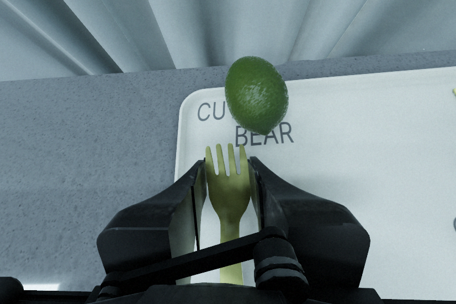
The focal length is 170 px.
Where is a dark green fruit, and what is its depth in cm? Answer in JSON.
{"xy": [252, 106], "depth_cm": 15.2}
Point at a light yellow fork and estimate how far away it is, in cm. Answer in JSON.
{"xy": [234, 197], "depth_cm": 10.4}
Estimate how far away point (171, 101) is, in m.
0.234
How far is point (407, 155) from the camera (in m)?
0.173
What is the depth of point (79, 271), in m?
0.158
